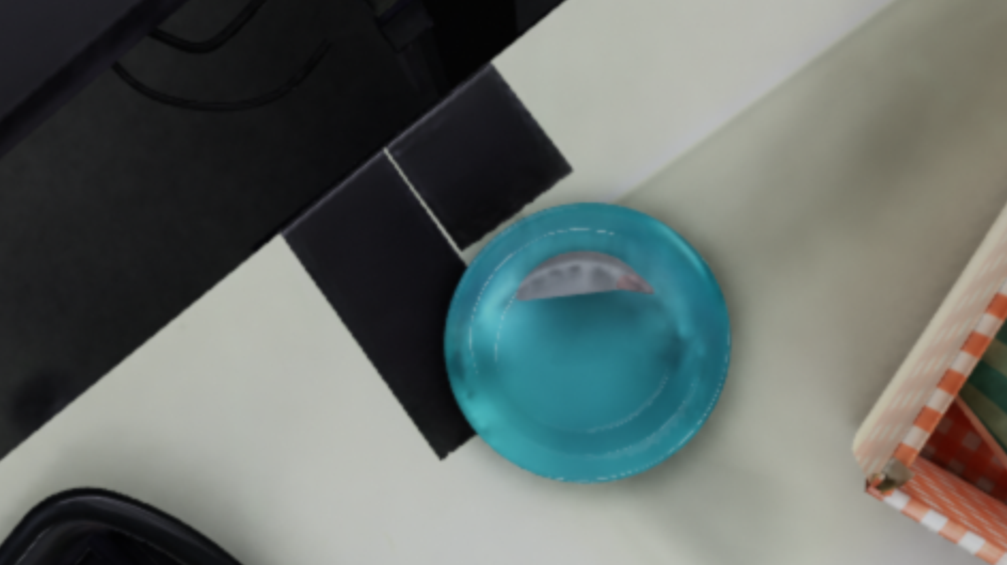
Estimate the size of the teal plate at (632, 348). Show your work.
Real span ≈ 9.9 cm
Opposite edges: (486, 443), (688, 241)
Apparent span = √((688 − 486)² + (443 − 241)²) = 286 px
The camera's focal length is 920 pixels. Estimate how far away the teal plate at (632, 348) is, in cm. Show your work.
Distance from the camera = focal length × real span ÷ apparent span = 920 × 9.9 ÷ 286 = 31.8 cm
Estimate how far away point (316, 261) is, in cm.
34.7
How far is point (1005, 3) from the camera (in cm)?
31.0
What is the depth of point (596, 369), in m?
0.329
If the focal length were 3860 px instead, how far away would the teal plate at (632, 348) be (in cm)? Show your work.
Distance from the camera = focal length × real span ÷ apparent span = 3860 × 9.9 ÷ 286 = 133.6 cm
